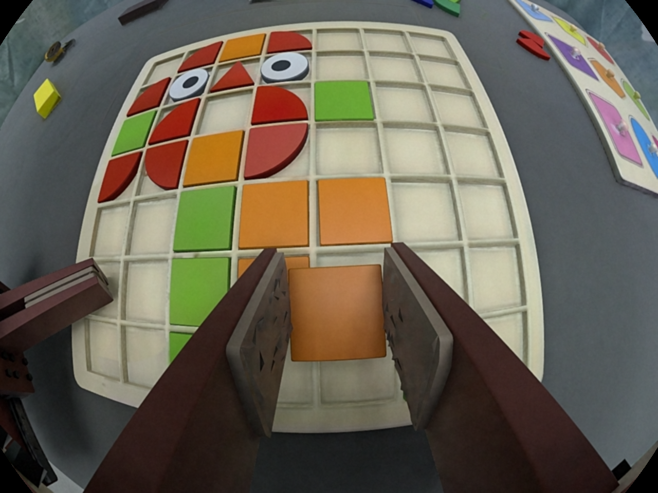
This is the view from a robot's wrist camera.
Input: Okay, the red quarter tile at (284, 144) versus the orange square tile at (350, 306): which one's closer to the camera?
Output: orange square tile
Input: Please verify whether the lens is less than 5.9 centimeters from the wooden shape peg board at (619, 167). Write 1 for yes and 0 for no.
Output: 0
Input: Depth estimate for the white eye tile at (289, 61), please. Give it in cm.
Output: 12
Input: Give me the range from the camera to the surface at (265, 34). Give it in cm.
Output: 13
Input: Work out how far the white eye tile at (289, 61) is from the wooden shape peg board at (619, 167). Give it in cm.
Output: 24
